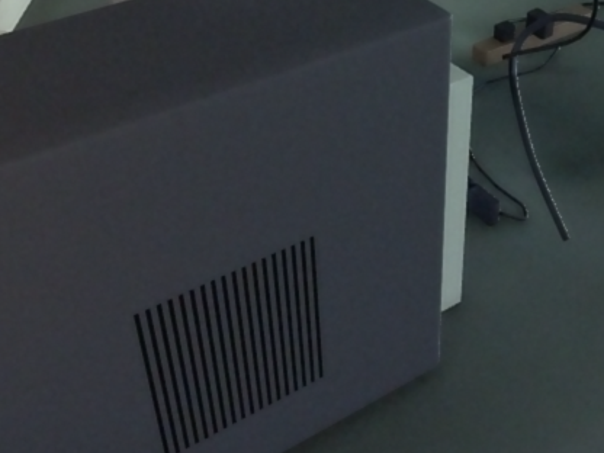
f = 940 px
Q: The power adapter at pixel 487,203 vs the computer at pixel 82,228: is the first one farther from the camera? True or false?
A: True.
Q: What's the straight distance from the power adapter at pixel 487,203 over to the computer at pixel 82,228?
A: 629 millimeters.
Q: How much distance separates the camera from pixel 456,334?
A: 1031 millimeters.
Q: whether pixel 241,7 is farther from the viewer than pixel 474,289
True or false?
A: False.
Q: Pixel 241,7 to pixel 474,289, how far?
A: 484 millimeters.
